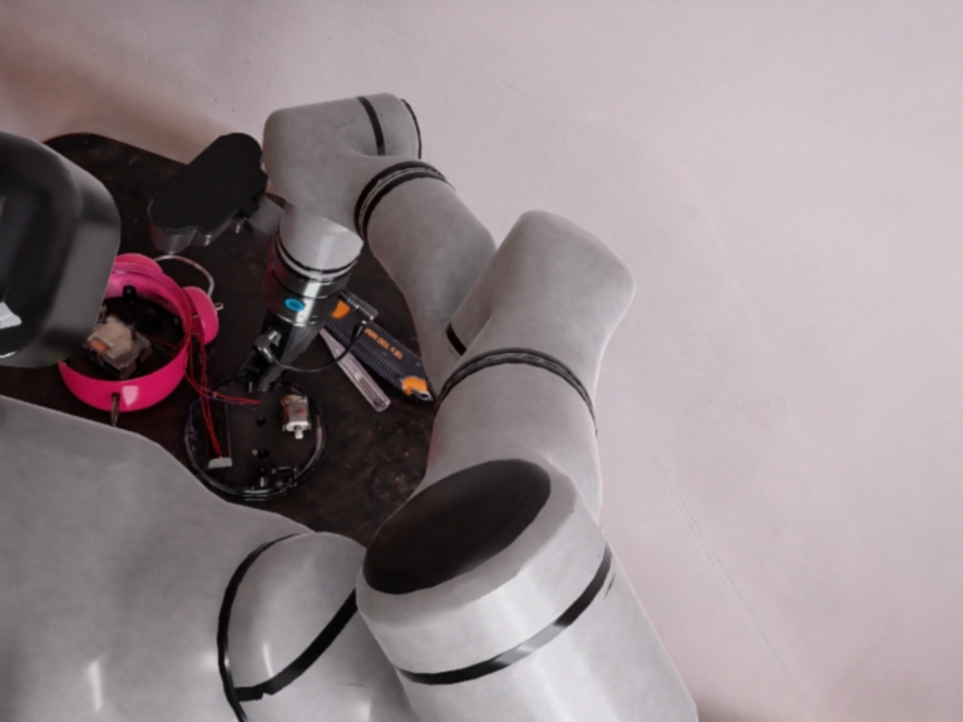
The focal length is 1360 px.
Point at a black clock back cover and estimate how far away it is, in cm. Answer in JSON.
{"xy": [281, 436], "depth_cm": 112.2}
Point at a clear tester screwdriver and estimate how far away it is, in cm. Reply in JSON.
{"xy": [374, 392], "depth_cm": 114.6}
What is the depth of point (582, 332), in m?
0.62
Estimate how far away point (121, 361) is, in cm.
110.2
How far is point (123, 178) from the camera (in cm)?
124.4
